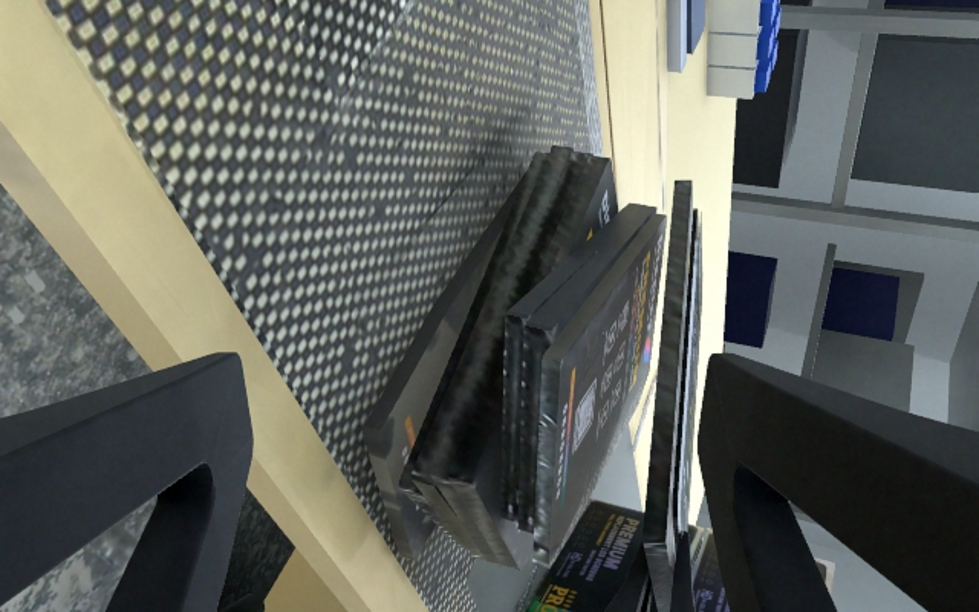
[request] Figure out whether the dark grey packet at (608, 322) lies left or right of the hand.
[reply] right
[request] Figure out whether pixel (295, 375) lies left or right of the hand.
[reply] left
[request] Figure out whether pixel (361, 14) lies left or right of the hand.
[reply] left
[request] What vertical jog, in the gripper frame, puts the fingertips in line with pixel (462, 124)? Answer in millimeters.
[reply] The TCP, moving up or down in gripper coordinates to center on pixel (462, 124), needs to go 39 mm down.
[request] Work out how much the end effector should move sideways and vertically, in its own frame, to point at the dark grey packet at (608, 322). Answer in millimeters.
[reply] The gripper should go 52 mm right and 109 mm down.
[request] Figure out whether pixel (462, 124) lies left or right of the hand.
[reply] left
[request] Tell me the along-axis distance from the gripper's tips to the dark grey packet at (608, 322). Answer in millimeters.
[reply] Roughly 225 mm.
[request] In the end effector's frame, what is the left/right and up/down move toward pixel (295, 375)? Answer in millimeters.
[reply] The sideways and vertical offset from the gripper's axis to pixel (295, 375) is 65 mm left and 94 mm down.
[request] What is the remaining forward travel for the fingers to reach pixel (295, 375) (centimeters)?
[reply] Close to 15.7 cm.
